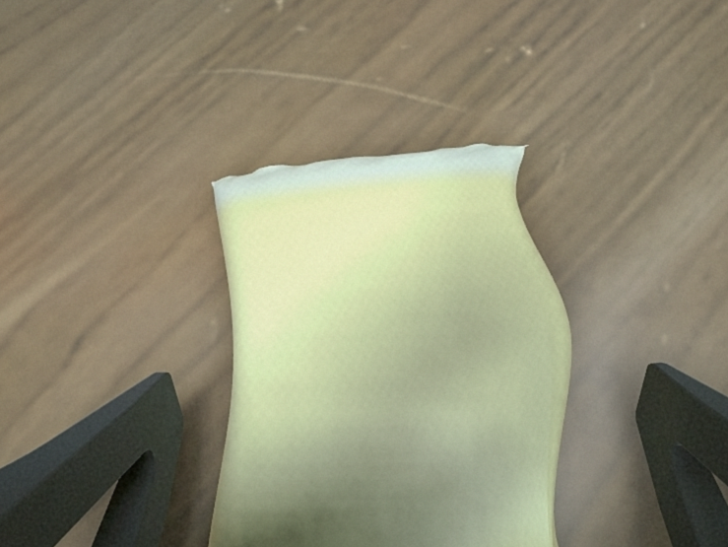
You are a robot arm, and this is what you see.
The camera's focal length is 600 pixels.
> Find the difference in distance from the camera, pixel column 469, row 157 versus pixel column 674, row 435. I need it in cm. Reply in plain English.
Pixel column 469, row 157 is 4.4 centimeters farther back.
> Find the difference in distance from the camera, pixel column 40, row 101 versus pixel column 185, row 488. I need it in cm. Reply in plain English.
Pixel column 40, row 101 is 3.8 centimeters farther back.
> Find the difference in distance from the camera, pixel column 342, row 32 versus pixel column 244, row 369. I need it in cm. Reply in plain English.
Pixel column 342, row 32 is 5.0 centimeters farther back.
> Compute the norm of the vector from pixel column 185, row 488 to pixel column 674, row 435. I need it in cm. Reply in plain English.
Around 10.0 centimeters, point to point.
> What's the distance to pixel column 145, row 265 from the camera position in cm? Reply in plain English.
Approximately 15.4 centimeters.
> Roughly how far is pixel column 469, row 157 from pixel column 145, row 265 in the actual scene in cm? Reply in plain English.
Estimated: 8.5 centimeters.
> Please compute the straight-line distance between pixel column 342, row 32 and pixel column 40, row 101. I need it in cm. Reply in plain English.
Around 8.9 centimeters, point to point.
